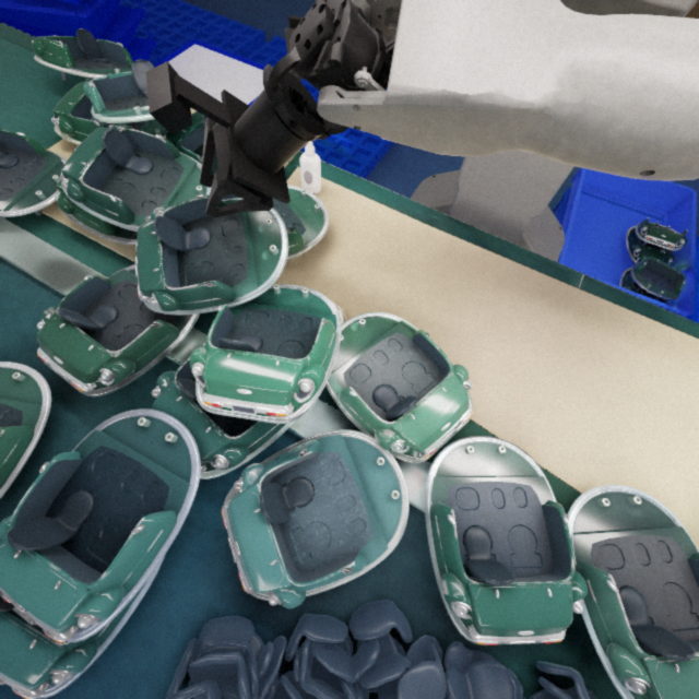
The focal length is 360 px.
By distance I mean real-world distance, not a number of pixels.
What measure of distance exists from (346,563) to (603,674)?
295 millimetres

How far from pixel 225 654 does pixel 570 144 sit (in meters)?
0.520

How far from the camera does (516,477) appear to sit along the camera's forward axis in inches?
15.82

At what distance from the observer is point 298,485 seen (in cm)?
38.7

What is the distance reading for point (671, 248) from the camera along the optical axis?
1.149 meters

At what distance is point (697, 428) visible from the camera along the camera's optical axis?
1.559 ft

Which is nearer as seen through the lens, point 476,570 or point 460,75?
point 460,75

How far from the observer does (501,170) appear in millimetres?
685

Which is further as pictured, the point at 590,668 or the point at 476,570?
the point at 590,668

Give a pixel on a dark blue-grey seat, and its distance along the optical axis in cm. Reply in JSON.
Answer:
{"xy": [469, 656], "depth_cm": 36.4}

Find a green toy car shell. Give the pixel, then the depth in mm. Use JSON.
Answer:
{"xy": [239, 256], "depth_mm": 438}

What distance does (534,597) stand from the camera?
1.073 feet

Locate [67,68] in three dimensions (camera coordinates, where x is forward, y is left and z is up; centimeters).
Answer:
(62.7, 49.0, 48.8)

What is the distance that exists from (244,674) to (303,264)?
0.476 metres

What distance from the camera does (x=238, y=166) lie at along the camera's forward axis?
343mm

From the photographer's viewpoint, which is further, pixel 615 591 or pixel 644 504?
pixel 644 504

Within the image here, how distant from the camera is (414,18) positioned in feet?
0.863

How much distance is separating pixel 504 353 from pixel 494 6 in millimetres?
373

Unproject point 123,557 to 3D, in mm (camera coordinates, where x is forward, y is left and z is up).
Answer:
(298, 186, -171)
